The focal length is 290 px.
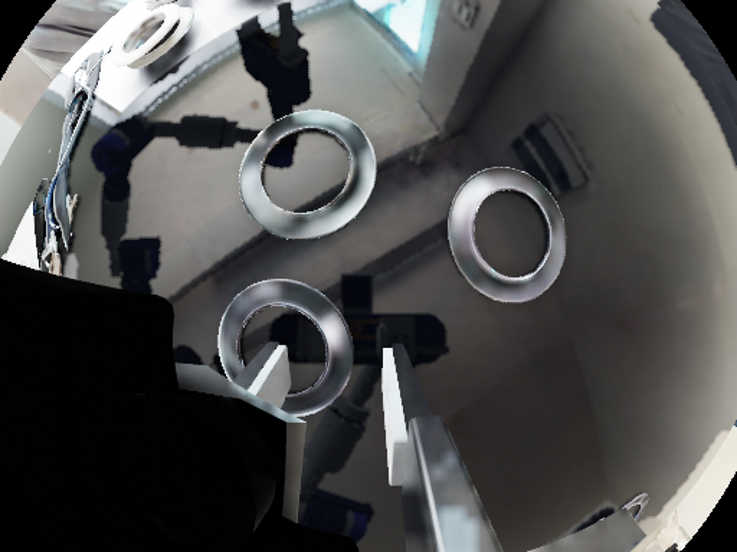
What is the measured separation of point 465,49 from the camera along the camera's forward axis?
126 millimetres

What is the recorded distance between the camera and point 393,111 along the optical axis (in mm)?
126

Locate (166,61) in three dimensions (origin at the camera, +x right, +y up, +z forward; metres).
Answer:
(-0.145, 0.154, 0.128)

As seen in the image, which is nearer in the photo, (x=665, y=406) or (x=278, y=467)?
(x=278, y=467)

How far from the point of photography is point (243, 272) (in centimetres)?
12.6

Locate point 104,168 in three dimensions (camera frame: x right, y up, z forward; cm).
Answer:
(-18.1, 7.3, 12.7)

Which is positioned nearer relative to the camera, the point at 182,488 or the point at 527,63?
the point at 182,488

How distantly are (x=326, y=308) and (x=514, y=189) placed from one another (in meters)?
0.105

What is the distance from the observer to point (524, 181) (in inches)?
4.86

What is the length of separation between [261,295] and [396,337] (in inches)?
2.51

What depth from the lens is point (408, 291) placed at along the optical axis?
0.125 metres

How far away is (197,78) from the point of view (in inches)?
5.00

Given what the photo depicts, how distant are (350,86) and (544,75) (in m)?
0.124

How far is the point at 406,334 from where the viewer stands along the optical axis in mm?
125

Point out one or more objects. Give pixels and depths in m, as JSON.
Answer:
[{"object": "white ring", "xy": [164, 29], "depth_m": 0.109}, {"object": "keys", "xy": [64, 204], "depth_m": 0.126}]

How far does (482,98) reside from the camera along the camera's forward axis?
0.412 ft

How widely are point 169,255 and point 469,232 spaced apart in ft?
0.496
